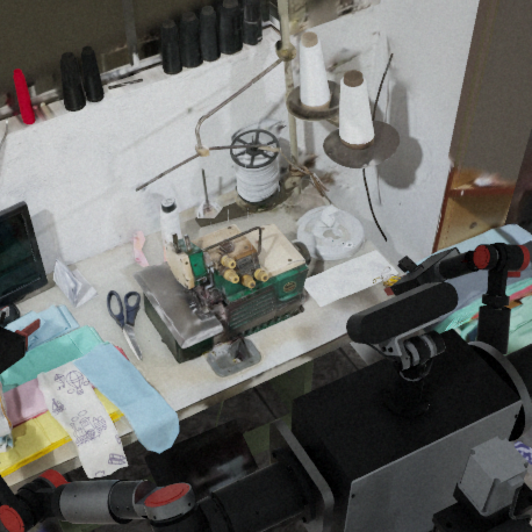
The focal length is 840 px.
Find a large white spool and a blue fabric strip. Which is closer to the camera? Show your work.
Large white spool: at (249, 175), depth ≈ 200.3 cm
Blue fabric strip: at (162, 419), depth ≈ 175.1 cm
Comparison: 175.1 < 200.3
Answer: blue fabric strip
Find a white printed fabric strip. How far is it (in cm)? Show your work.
Position in the image: (79, 404)
Edges: (53, 369), (113, 471)
Apparent span = √((113 − 53)² + (471 − 369)²) = 118 px
True span ≈ 26.1 cm
Distance = focal length × true span / apparent span = 840 × 26.1 / 118 = 185.8 cm
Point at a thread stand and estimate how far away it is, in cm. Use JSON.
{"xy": [333, 146], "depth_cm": 180.5}
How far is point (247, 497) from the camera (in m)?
1.21
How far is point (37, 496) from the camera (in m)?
1.40
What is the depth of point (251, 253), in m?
1.80
